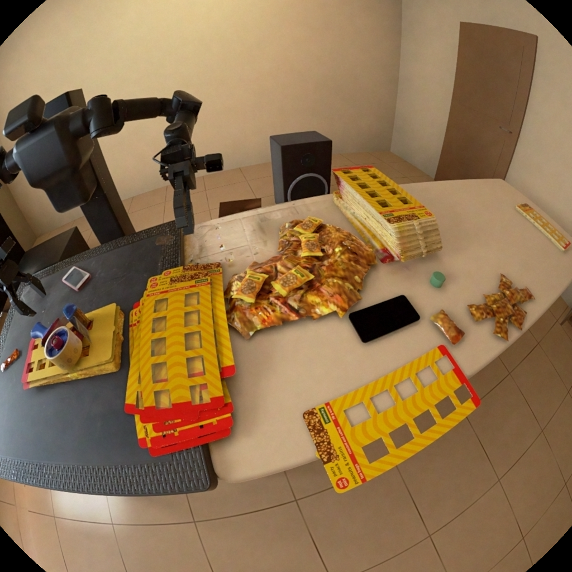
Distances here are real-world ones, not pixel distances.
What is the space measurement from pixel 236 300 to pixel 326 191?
1.690 meters

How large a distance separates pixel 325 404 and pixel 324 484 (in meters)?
0.767

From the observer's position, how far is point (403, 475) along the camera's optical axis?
0.834 m

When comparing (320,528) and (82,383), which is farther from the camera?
(320,528)

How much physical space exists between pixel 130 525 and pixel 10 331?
0.988 m

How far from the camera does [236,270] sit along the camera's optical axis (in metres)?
0.652

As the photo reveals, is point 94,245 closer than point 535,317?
No

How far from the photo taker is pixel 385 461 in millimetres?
339

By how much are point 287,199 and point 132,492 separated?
6.448 ft

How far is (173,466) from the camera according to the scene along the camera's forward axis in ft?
1.090

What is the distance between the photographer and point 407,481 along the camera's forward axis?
0.813 metres

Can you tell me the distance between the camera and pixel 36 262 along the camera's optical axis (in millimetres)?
1361

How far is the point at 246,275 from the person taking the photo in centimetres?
58.7

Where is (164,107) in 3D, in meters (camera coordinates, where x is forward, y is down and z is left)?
(0.703, -0.647, 0.440)

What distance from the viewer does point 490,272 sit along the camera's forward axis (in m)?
0.605

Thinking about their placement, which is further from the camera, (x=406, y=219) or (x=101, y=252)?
(x=101, y=252)

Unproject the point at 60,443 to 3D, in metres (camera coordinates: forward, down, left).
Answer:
(0.323, 0.337, 0.483)
